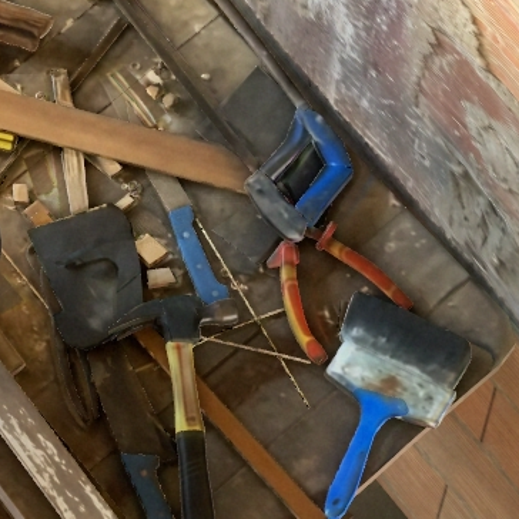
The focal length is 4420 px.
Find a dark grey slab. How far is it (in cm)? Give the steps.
Pixel: (80, 268)
Opposite edges: (52, 290), (139, 263)
Apparent size = √((139 − 52)² + (290 − 263)²) = 91 px
Actual size ≈ 9.2 cm
Distance from the camera = focal length × actual size / apparent size = 4420 × 9.2 / 91 = 446.9 cm
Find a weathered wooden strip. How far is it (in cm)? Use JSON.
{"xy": [69, 496], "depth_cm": 430.1}
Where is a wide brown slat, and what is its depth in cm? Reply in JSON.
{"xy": [91, 133], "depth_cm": 451.3}
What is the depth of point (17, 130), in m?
4.51
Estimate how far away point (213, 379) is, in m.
4.42
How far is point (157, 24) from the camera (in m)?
4.58
